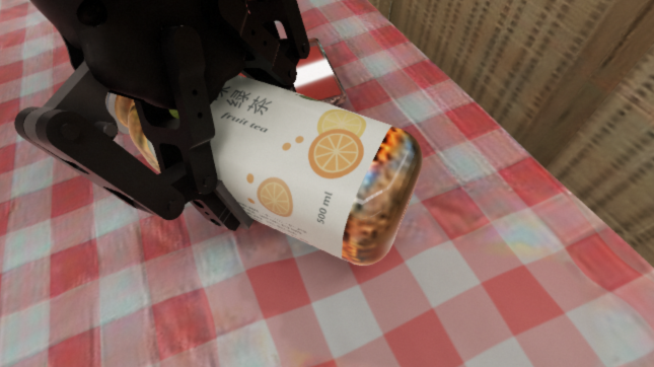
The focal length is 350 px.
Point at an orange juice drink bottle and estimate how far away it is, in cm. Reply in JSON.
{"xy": [293, 170], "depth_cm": 14.8}
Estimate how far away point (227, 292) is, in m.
0.216
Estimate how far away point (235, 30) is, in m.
0.147
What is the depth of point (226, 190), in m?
0.166
